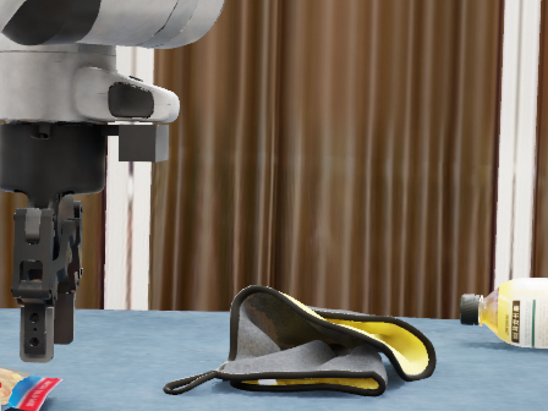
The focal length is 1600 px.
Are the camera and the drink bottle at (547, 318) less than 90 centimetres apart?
No
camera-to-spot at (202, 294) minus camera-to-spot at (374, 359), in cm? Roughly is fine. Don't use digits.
Seventy-eight centimetres
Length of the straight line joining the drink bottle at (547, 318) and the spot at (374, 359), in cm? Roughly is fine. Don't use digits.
Twenty-eight centimetres
